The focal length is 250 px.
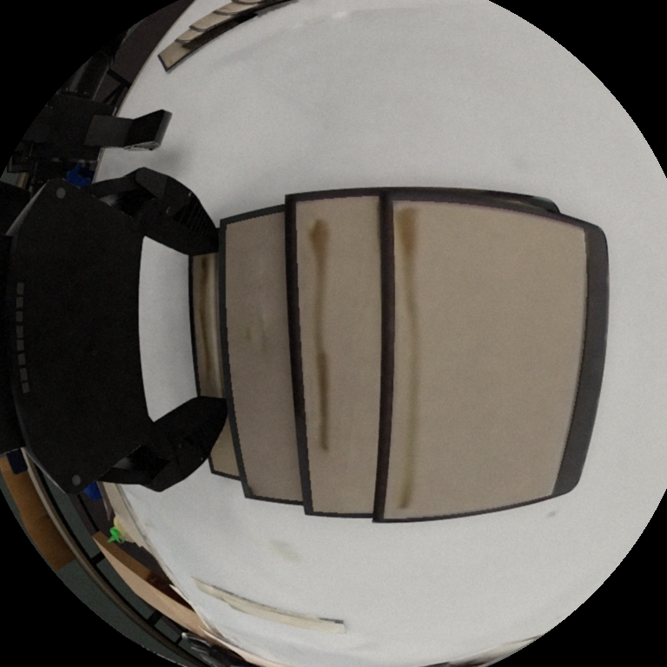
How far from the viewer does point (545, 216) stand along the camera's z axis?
0.094 m

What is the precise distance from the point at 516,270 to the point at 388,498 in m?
0.138

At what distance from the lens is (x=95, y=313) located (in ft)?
0.157

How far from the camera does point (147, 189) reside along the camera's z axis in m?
0.074

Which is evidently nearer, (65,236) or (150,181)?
(65,236)

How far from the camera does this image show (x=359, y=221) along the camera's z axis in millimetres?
113

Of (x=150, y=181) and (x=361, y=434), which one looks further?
(x=361, y=434)

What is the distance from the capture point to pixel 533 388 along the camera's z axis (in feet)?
0.348

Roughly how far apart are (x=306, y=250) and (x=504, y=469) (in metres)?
0.165

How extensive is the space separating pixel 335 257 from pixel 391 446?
9.8 centimetres

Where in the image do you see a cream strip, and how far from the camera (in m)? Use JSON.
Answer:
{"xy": [278, 615], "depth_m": 0.173}

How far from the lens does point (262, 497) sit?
0.456 ft

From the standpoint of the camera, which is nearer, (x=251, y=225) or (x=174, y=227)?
(x=174, y=227)

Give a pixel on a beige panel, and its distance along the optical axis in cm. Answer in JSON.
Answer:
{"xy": [473, 277], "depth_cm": 10.4}

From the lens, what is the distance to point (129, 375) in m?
0.061

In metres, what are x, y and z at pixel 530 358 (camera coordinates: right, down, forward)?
(0.103, 0.013, 0.105)

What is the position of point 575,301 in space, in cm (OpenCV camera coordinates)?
(13.9, -1.8, 9.7)

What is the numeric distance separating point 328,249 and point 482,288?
76 millimetres

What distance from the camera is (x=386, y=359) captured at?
11.8 cm
